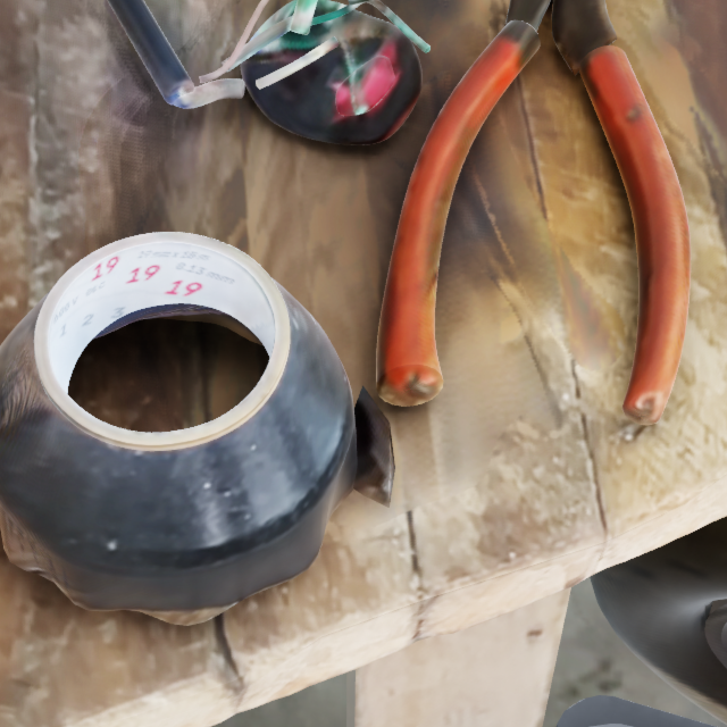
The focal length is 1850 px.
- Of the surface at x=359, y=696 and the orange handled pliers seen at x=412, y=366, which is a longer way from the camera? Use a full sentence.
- From the camera's viewpoint, the farther of the surface at x=359, y=696 and the orange handled pliers seen at x=412, y=366 is the surface at x=359, y=696.
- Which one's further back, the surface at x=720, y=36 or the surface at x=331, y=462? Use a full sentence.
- When the surface at x=720, y=36 and the surface at x=331, y=462 are compared by camera distance, the farther is the surface at x=720, y=36.
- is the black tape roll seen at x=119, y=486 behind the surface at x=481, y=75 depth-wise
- no
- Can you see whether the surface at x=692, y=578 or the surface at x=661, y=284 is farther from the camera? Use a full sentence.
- Comparing the surface at x=692, y=578 with the surface at x=661, y=284, the object at greater depth is the surface at x=692, y=578.
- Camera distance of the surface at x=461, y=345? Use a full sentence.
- The estimated depth of the surface at x=461, y=345 from the camera is 433 millimetres.
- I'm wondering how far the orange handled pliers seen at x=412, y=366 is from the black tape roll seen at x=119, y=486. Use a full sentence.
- Between the black tape roll seen at x=119, y=486 and the orange handled pliers seen at x=412, y=366, the distance is 79 millimetres.
